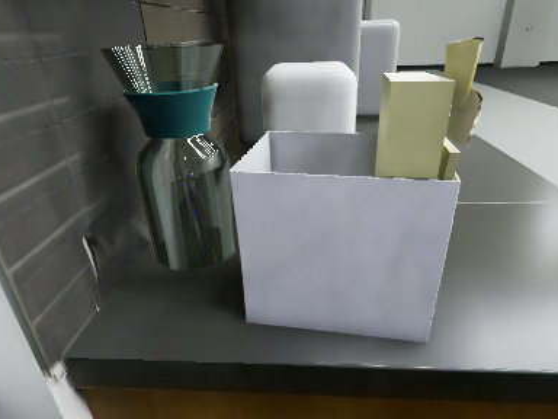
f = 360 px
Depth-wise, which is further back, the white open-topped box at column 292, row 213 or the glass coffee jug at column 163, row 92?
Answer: glass coffee jug
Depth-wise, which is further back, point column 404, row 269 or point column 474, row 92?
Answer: point column 404, row 269
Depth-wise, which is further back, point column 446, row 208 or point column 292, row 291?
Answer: point column 292, row 291
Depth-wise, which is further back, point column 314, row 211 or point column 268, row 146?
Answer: point column 268, row 146
